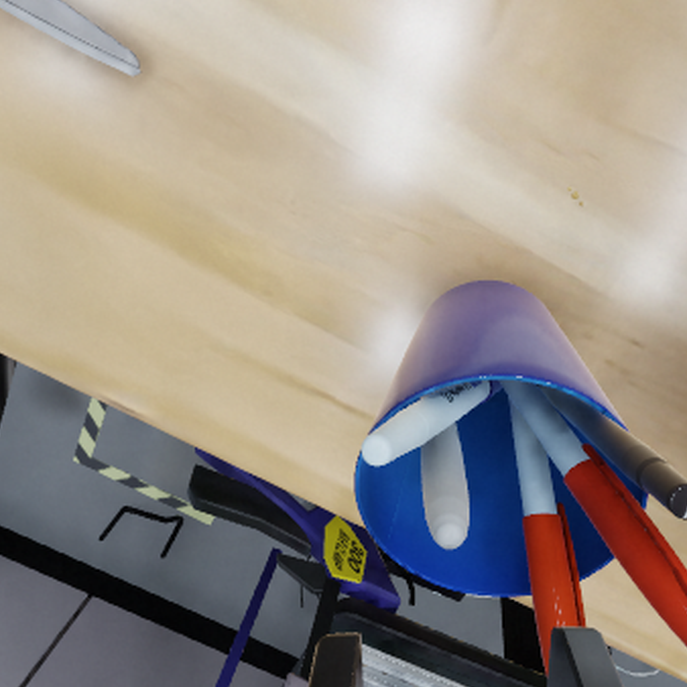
distance camera to the black pen near (681, 505) - 2.9 inches
estimated depth of the surface at (334, 600) - 16.9 inches
the light grey pen near (444, 448) z-depth - 5.1 inches
foreground pick, the thin light gray pen near (411, 419) vs the white orange-red pen near (570, 454) - the thin light gray pen
measured depth of the surface at (507, 78) - 6.9 inches
the surface at (407, 429) depth (from camera) - 4.4 inches
